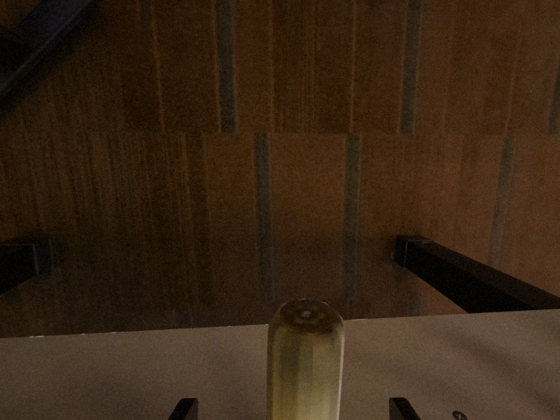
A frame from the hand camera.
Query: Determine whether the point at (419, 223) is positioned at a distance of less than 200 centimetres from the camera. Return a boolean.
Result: True
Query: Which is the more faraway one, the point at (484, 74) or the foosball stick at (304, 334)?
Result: point at (484, 74)
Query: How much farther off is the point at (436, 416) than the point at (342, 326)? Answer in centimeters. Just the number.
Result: 13.7
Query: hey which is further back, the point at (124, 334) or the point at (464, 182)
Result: point at (464, 182)
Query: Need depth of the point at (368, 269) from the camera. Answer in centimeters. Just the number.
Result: 103.5
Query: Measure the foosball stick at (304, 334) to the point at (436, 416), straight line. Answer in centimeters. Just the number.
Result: 25.6
